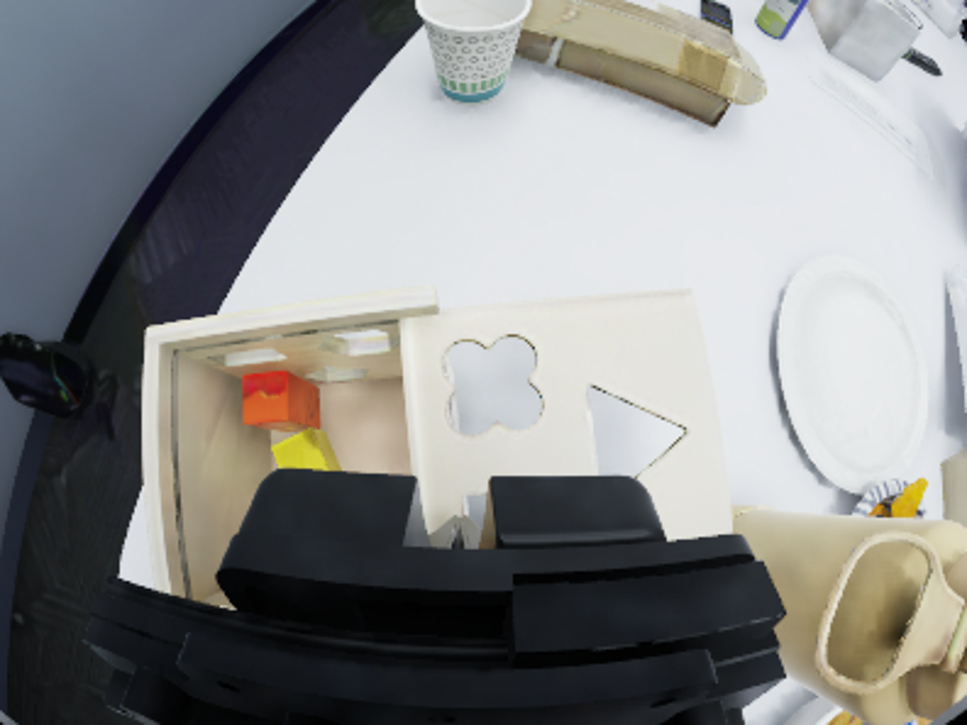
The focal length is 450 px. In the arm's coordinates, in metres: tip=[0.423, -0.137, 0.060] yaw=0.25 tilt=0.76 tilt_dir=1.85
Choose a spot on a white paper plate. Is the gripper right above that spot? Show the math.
White paper plate: at (841, 362)
Spot straight below the gripper: (460, 521)
Error right in the image ≈ 0.329 m
Error up in the image ≈ 0.099 m
Image right, in the arm's axes = (cos(yaw), sin(yaw)) = (cos(0.25), sin(0.25)) = (0.969, 0.247)
Image up, in the arm's axes = (-sin(yaw), cos(yaw)) = (-0.247, 0.969)
Move = error right × image right + error up × image up = 0.329 × (0.969, 0.247) + 0.099 × (-0.247, 0.969) = (0.294, 0.177) m
Target = tip + move = (0.423, -0.137) + (0.294, 0.177) = (0.717, 0.040) m
Length of the move = √(0.294² + 0.177²) = 0.343 m
Lined up (within 0.02 m)? 0.343 ≥ 0.02, so no
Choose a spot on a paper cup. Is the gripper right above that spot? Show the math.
Paper cup: at (470, 42)
Spot straight below the gripper: (460, 521)
Error right in the image ≈ -0.006 m (measured parallel to the ground, though from here the point appears right of the landing spot)
Error up in the image ≈ 0.313 m
Image right, in the arm's axes = (cos(yaw), sin(yaw)) = (cos(0.25), sin(0.25)) = (0.969, 0.247)
Image up, in the arm's axes = (-sin(yaw), cos(yaw)) = (-0.247, 0.969)
Move = error right × image right + error up × image up = -0.006 × (0.969, 0.247) + 0.313 × (-0.247, 0.969) = (-0.083, 0.302) m
Target = tip + move = (0.423, -0.137) + (-0.083, 0.302) = (0.340, 0.165) m
Length of the move = √((-0.083)² + 0.302²) = 0.313 m
Lined up (within 0.02 m)? 0.313 ≥ 0.02, so no
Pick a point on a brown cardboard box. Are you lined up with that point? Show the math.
Brown cardboard box: at (575, 18)
Spot straight below the gripper: (460, 521)
Error right in the image ≈ 0.084 m
Error up in the image ≈ 0.384 m
Image right, in the arm's axes = (cos(yaw), sin(yaw)) = (cos(0.25), sin(0.25)) = (0.969, 0.247)
Image up, in the arm's axes = (-sin(yaw), cos(yaw)) = (-0.247, 0.969)
Move = error right × image right + error up × image up = 0.084 × (0.969, 0.247) + 0.384 × (-0.247, 0.969) = (-0.013, 0.393) m
Target = tip + move = (0.423, -0.137) + (-0.013, 0.393) = (0.410, 0.256) m
Length of the move = √((-0.013)² + 0.393²) = 0.393 m
Lined up (within 0.02 m)? 0.393 ≥ 0.02, so no
